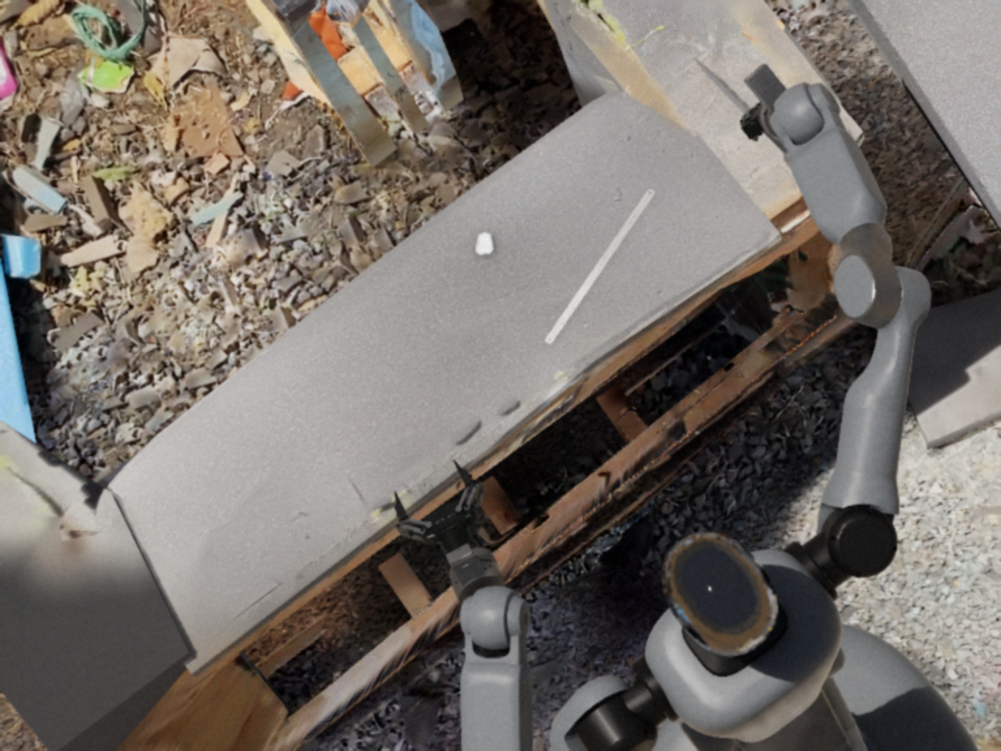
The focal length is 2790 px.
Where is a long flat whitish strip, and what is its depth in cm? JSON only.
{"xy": [591, 279], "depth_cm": 449.8}
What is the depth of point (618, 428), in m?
5.349
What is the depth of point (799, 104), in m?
4.141
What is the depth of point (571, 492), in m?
5.041
